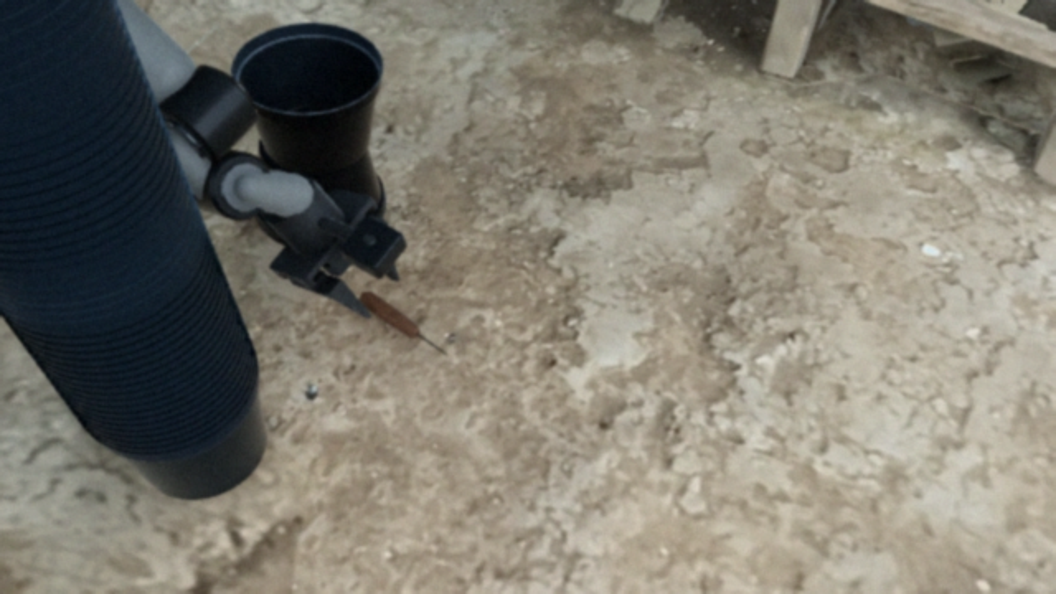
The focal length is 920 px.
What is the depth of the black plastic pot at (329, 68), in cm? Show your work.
Actual size ≈ 15.8 cm
Edges: (306, 23), (306, 173)
Apparent size = 173 - 23 = 150 px
Depth = focal length × actual size / apparent size = 920 × 15.8 / 150 = 96.9 cm
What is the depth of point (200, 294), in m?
0.635
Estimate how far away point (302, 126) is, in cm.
87.1
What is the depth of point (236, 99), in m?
0.744
